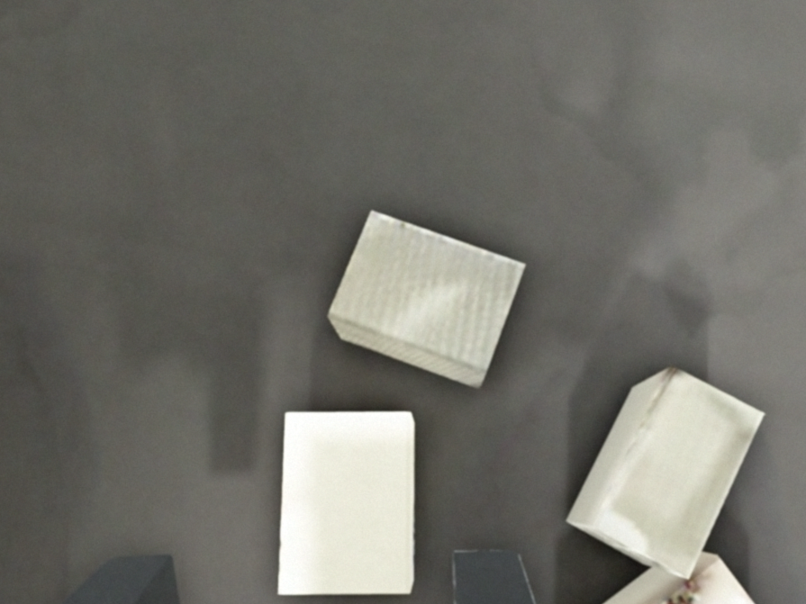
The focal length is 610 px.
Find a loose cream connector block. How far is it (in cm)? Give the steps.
Location: (373, 488)
Edges: (345, 413), (345, 593)
Size in the image = 593 − 413 = 180 px
Physical size ≈ 2.4 cm
Distance = focal length × physical size / size in the image = 610 × 2.4 / 180 = 8.1 cm
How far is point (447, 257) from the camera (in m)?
0.089
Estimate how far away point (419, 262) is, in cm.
8.9
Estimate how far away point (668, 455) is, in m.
0.081
